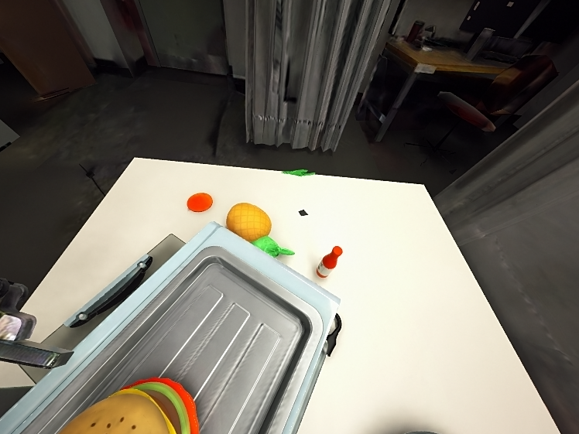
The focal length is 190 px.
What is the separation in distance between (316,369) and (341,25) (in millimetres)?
1596

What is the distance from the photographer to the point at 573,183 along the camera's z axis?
0.498 metres

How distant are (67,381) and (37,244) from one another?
1635 mm

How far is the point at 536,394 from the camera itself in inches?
13.57

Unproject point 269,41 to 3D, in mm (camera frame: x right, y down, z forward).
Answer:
(-130, -1133, 1222)

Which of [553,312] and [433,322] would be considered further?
[553,312]

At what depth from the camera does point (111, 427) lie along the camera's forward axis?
99mm

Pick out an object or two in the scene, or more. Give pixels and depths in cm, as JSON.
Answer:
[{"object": "light blue appliance", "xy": [91, 316], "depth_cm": 29.1}, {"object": "flat orange disc", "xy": [198, 200], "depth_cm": 48.6}, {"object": "red sauce bottle", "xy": [330, 261], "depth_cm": 35.5}]

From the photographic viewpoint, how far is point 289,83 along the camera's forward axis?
4.629 feet

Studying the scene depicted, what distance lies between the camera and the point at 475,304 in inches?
16.75

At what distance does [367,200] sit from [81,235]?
70.0 centimetres

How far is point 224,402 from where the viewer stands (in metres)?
0.150

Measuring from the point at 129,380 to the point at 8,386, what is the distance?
1.050ft

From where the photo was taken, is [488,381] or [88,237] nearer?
[488,381]

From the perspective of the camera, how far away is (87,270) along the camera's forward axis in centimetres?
36.7

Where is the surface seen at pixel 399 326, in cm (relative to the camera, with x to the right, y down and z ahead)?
(21.6, 21.6, 38.0)

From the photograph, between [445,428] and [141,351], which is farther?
[445,428]

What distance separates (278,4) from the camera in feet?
3.436
